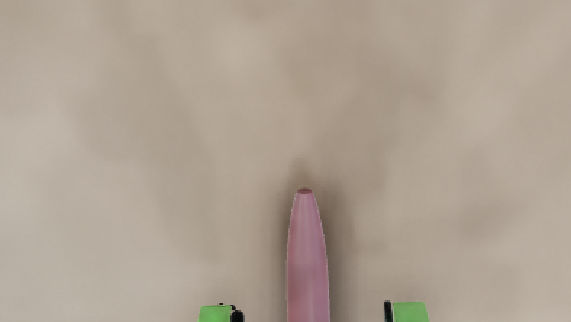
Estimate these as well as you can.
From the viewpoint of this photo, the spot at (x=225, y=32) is 0.16 metres away.
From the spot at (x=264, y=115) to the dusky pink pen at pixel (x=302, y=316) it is 0.05 metres.
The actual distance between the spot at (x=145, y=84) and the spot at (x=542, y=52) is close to 0.09 metres.
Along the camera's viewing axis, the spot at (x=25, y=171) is 0.17 metres out.
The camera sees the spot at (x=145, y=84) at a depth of 0.16 metres.
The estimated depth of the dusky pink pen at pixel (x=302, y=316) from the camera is 0.17 metres.
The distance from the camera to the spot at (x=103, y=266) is 0.18 metres.
